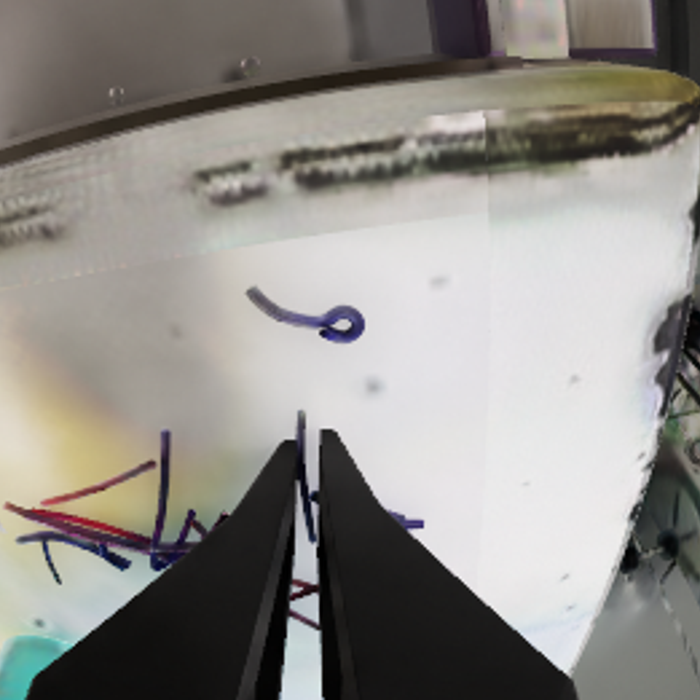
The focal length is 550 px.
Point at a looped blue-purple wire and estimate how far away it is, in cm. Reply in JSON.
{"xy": [309, 323], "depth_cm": 9.5}
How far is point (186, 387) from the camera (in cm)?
10.5
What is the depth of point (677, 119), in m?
0.078
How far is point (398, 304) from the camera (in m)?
0.096
